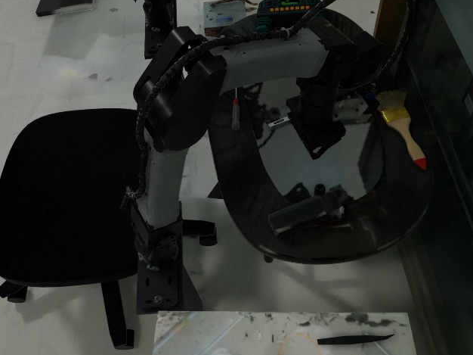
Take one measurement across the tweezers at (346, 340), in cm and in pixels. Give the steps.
Actual size: about 10.2 cm
Opposite edges: (318, 344), (395, 334)
Size in pixels = sqrt((395 - 318)^2 + (344 - 334)^2) = 78 px
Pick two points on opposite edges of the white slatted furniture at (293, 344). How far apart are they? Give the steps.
Actual size: about 35.2 cm
Opposite edges: (153, 344), (414, 344)
Size in pixels = 414 - 153 = 261 px
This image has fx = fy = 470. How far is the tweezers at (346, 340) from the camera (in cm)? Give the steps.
Depth = focal length * actual size / size in pixels = 470 * 10.2 / 78 = 61.5 cm
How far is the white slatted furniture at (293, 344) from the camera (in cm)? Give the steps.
Depth = focal length * actual size / size in pixels = 470 * 35.2 / 261 = 63.4 cm
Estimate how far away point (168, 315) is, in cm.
69.8
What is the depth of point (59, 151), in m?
1.217
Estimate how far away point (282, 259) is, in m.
0.868
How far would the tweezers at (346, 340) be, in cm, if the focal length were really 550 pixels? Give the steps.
Depth = focal length * actual size / size in pixels = 550 * 10.2 / 78 = 71.9 cm
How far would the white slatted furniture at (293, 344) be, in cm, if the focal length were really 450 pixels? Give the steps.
Depth = focal length * actual size / size in pixels = 450 * 35.2 / 261 = 60.7 cm
